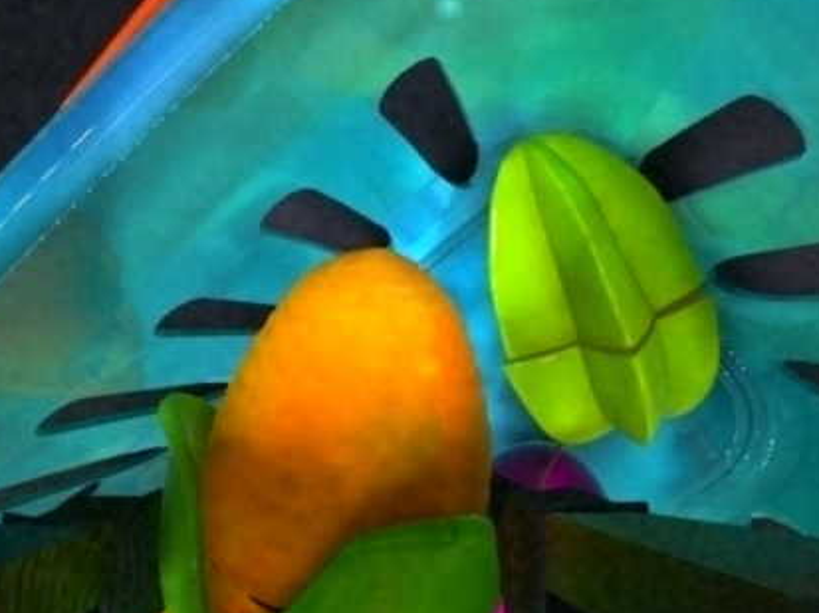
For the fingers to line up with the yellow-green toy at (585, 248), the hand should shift 5.2 cm to the right.
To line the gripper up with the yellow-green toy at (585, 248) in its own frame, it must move 3.0 cm up.
